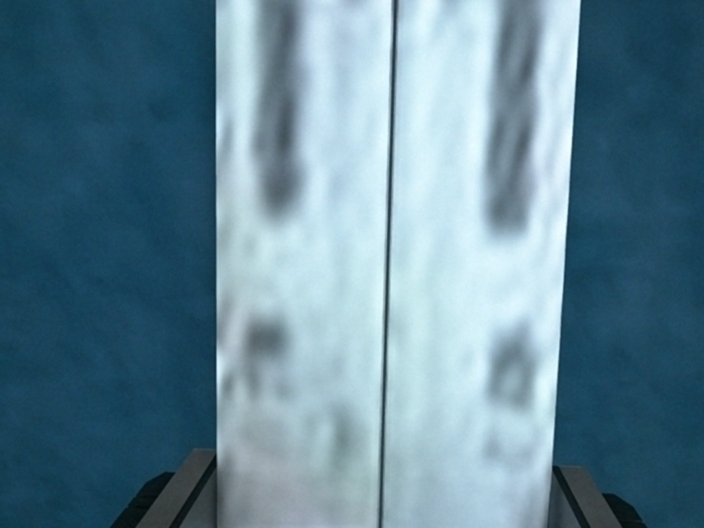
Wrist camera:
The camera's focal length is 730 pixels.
Operator: Determine whether point (669, 3) is located at a distance greater than 40 centimetres from the camera. Answer yes or no.
Robot: no
Operator: Along the viewing direction, how far away is point (203, 289)? (Unit: centimeters) Use a full sentence.
Robot: Relative to the camera, point (203, 289) sits at a depth of 21.2 centimetres.
Operator: Can you measure point (251, 507) to point (669, 3)? (Unit: centimeters) Use a full sentence.
Robot: The straight-line distance between point (251, 507) and point (669, 3) is 16.3 centimetres.
Operator: Check whether the distance from the camera to point (519, 94) exceeds 20 centimetres. Answer yes or no.
Robot: no
Operator: Checking: how far is point (555, 139) from my camera right now? (Unit: centimeters) Use a full sentence.
Robot: From the viewpoint of this photo, point (555, 139) is 12.4 centimetres away.
Operator: Between point (555, 139) and point (491, 137), how far is it? (Unit: centimeters) Use a full sentence.
Robot: The straight-line distance between point (491, 137) and point (555, 139) is 1.1 centimetres.
Operator: Estimate how far from the lens point (242, 115) is. (Unit: centimeters) Use a full sentence.
Robot: Point (242, 115) appears at a camera distance of 12.7 centimetres.
Operator: how far away is point (491, 137) from the camera in this shot
(Unit: centimeters) Use a full sentence.
Robot: Looking through the camera, point (491, 137) is about 12.4 centimetres away.
